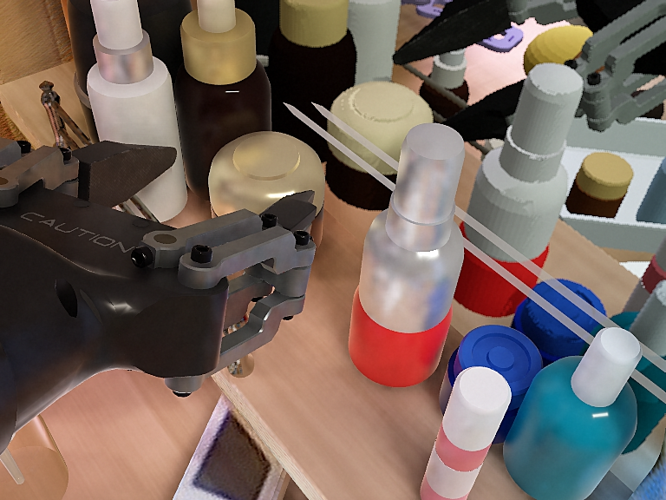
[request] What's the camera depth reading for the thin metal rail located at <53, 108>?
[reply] About 345 millimetres from the camera.
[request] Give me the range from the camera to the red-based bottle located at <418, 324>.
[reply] The red-based bottle located at <418, 324> sits about 252 millimetres away.
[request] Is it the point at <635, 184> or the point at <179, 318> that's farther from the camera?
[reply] My answer is the point at <635, 184>.
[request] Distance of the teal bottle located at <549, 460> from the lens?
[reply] Somewhere near 232 millimetres.
